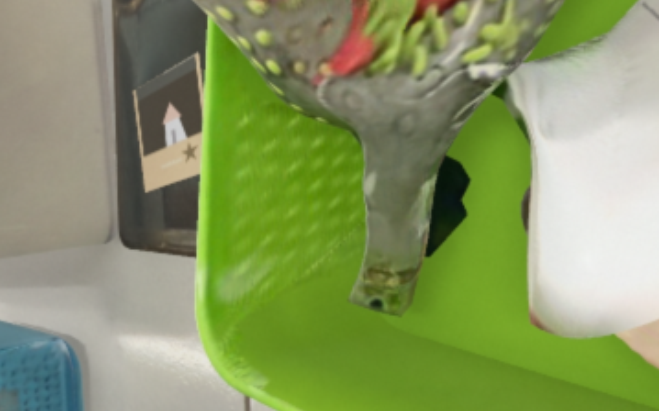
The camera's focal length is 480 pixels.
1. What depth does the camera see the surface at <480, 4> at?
9.4 centimeters
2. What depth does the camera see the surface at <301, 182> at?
12.3 centimeters
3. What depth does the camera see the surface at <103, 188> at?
27.2 centimeters
